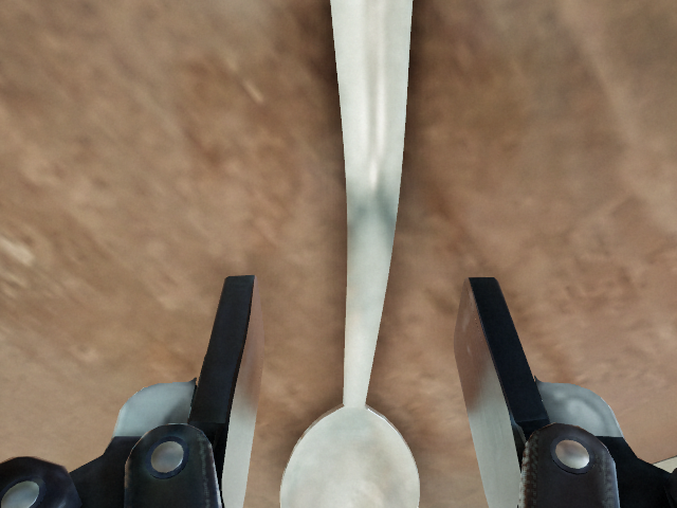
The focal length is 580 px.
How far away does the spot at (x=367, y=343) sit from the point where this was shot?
That's 13.7 cm.
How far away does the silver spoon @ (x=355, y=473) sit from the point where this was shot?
That's 18.2 cm.
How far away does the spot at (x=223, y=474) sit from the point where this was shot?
That's 8.4 cm.
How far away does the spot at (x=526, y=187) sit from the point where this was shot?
That's 12.4 cm.
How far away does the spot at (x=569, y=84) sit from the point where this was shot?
That's 11.0 cm.
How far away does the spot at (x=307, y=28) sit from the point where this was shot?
That's 10.4 cm.
